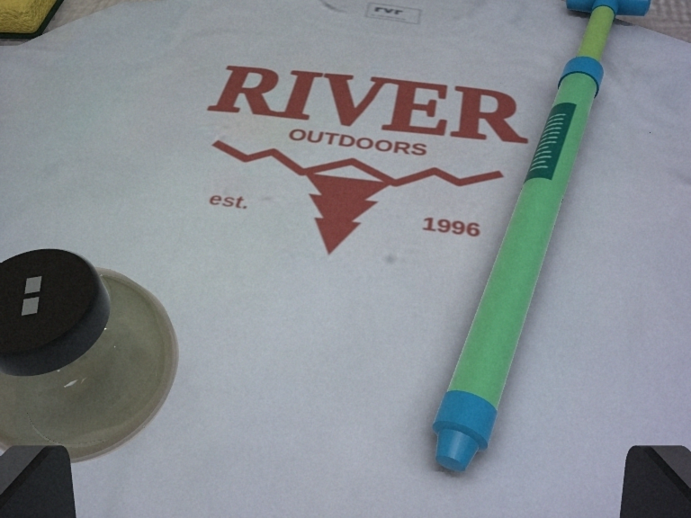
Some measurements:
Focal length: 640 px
Q1. What's the range from the camera to the spot at pixel (37, 64)? Answer in cm.
A1. 50.2

Q2. The spot at pixel (565, 4) is further than the spot at pixel (588, 287) by how much? Answer in cm.
A2. 18.0

Q3. Depth reading at the spot at pixel (402, 13)? Answer in cm.
A3. 52.3

Q4. is the spot at pixel (31, 294) closer than 10 centimetres to the camera
Reply YES or NO.
A4. NO

Q5. I'd like the distance from the camera to the spot at pixel (132, 127). Answer in cm.
A5. 45.0

Q6. How far away from the viewer does the spot at pixel (382, 65) sit? Answer in cm.
A6. 48.1

